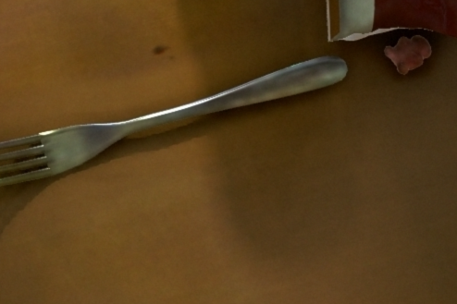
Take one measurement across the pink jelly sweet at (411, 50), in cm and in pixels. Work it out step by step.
True size ≈ 1.9 cm
Edges: (393, 62), (427, 41)
Size in pixels = √((427 - 393)² + (62 - 41)²) = 40 px
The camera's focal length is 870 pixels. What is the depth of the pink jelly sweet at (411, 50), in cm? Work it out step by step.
Depth = focal length × true size / size in pixels = 870 × 1.9 / 40 = 41.3 cm
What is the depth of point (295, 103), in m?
0.408
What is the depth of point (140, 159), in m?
0.399
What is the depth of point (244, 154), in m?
0.401
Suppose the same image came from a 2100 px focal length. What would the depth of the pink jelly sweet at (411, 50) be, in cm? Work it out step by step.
Depth = focal length × true size / size in pixels = 2100 × 1.9 / 40 = 99.8 cm
